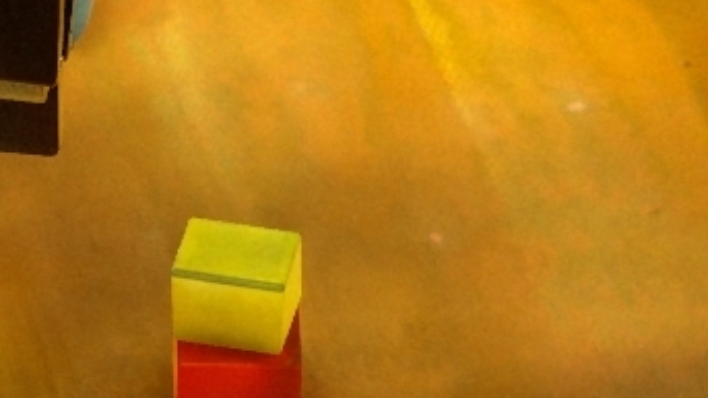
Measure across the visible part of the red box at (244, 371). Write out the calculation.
Real size ≈ 3.8 cm
Opposite edges: (173, 371), (303, 371)
Apparent size = 303 - 173 = 130 px
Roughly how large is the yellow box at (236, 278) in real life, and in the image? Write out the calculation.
Real size ≈ 3.6 cm
Opposite edges: (227, 346), (244, 224)
Apparent size = √((244 - 227)² + (346 - 224)²) = 123 px
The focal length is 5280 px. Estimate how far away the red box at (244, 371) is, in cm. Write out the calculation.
Distance = focal length × real size / apparent size = 5280 × 3.8 / 130 = 154.3 cm
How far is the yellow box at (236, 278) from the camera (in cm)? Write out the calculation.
Distance = focal length × real size / apparent size = 5280 × 3.6 / 123 = 154.5 cm
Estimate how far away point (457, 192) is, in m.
1.665
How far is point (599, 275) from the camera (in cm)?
163.7
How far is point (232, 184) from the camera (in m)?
1.663
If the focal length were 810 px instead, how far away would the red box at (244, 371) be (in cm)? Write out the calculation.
Distance = focal length × real size / apparent size = 810 × 3.8 / 130 = 23.7 cm
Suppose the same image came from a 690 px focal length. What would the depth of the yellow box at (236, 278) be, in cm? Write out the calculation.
Distance = focal length × real size / apparent size = 690 × 3.6 / 123 = 20.2 cm
